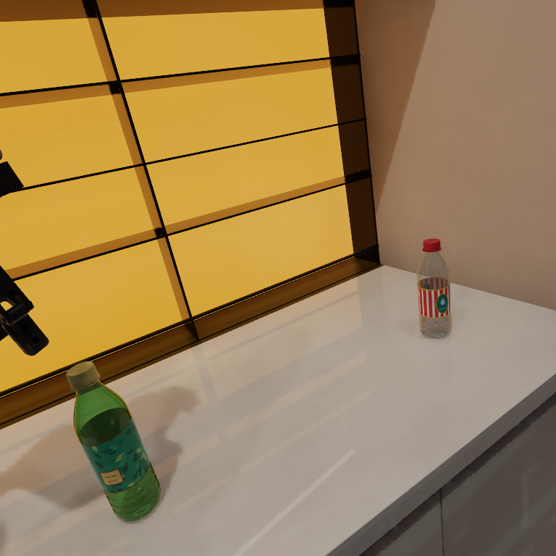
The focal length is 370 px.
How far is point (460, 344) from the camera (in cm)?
70.4
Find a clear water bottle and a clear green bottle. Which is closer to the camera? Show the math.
Clear water bottle: at (437, 305), depth ≈ 70.4 cm
Clear green bottle: at (129, 501), depth ≈ 46.6 cm
Comparison: 46.6 < 70.4
Answer: clear green bottle
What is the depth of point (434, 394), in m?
0.596
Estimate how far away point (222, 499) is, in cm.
49.1
